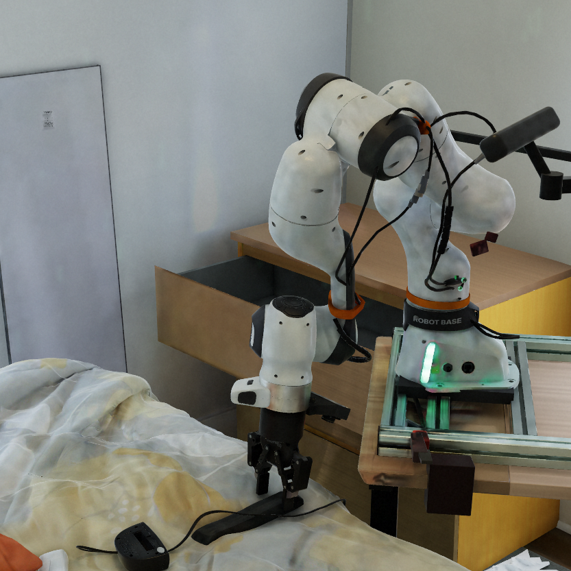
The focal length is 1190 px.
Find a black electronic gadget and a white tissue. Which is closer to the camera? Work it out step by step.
Black electronic gadget: pixel (138, 551), depth ~ 185.6 cm
White tissue: pixel (534, 563), depth ~ 306.8 cm
Compare the depths: 185.6 < 306.8
Closer to the camera: black electronic gadget
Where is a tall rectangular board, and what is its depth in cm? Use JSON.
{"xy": [62, 213], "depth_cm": 299.3}
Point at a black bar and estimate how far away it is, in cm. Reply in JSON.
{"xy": [237, 520], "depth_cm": 196.7}
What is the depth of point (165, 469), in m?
2.065
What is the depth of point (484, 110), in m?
3.176
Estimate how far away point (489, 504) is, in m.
3.023
